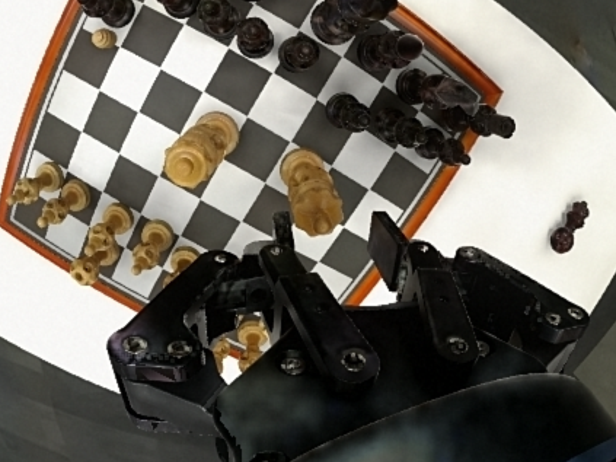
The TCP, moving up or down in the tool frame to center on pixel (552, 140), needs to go 2.7 cm up.
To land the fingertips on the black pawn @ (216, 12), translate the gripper 5.9 cm left, 11.0 cm up and 6.4 cm forward.
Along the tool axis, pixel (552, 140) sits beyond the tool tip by 14.0 cm.
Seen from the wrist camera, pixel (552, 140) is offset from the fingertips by 28.2 cm right.
